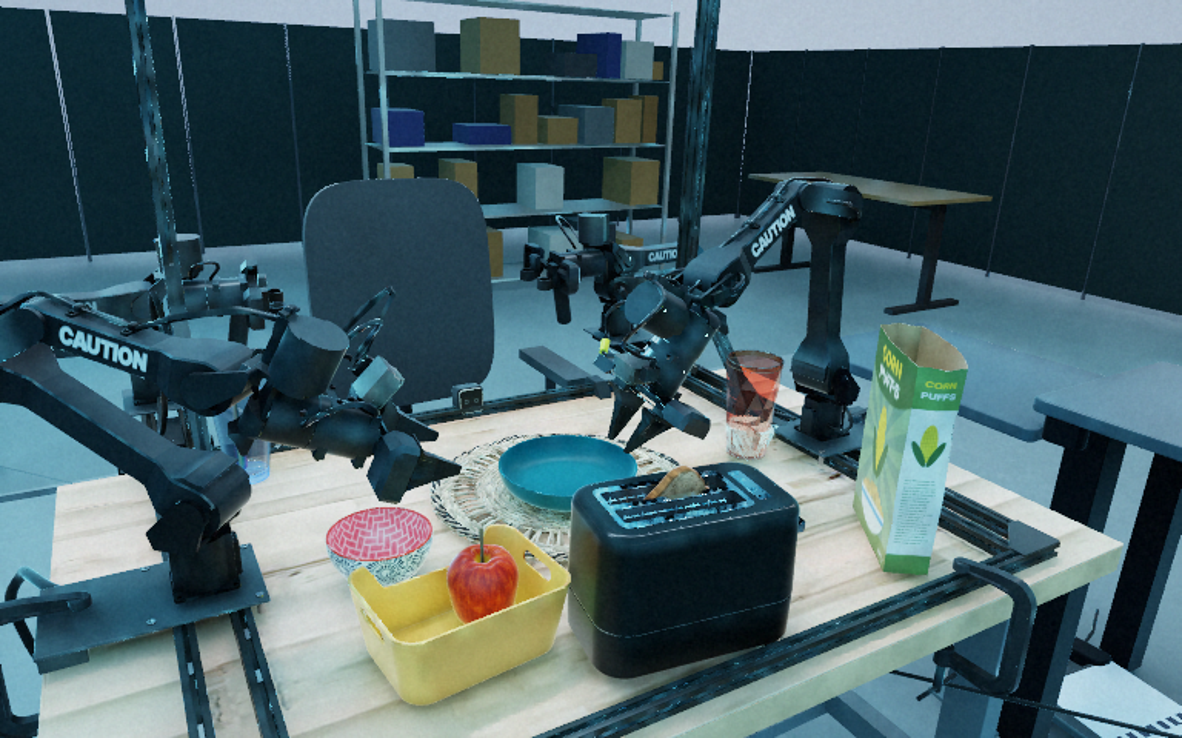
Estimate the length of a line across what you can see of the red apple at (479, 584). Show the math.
Real size ~ 8.1 cm
Edge pixels: (454, 611), (509, 553)
Size in the image = sqrt((509 - 454)**2 + (611 - 553)**2) = 80 px
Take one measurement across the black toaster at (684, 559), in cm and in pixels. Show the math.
Real size ~ 16.6 cm
Edge pixels: (674, 495), (700, 660)
Size in the image = sqrt((700 - 674)**2 + (660 - 495)**2) = 167 px
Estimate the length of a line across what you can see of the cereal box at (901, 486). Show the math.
Real size ~ 31.1 cm
Edge pixels: (888, 571), (926, 329)
Size in the image = sqrt((926 - 888)**2 + (571 - 329)**2) = 245 px
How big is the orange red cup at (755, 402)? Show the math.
Real size ~ 17.2 cm
Edge pixels: (755, 350), (755, 459)
Size in the image = 459 - 350 = 109 px
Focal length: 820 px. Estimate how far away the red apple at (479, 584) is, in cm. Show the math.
Depth = focal length * real size / size in the image = 820 * 8.1 / 80 = 83.0 cm
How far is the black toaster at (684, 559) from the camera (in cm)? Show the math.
Depth = focal length * real size / size in the image = 820 * 16.6 / 167 = 81.5 cm
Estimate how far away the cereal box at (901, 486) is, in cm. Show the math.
Depth = focal length * real size / size in the image = 820 * 31.1 / 245 = 104.1 cm
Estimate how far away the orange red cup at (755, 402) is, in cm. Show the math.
Depth = focal length * real size / size in the image = 820 * 17.2 / 109 = 129.4 cm
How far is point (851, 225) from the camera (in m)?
1.180
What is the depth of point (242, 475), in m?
0.870
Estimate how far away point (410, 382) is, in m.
2.077
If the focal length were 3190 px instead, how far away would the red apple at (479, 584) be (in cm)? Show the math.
Depth = focal length * real size / size in the image = 3190 * 8.1 / 80 = 323.0 cm
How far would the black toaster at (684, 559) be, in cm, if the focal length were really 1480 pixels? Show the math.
Depth = focal length * real size / size in the image = 1480 * 16.6 / 167 = 147.1 cm
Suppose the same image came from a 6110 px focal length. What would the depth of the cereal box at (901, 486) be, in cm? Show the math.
Depth = focal length * real size / size in the image = 6110 * 31.1 / 245 = 775.6 cm
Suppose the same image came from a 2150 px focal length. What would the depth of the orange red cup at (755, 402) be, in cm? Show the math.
Depth = focal length * real size / size in the image = 2150 * 17.2 / 109 = 339.3 cm
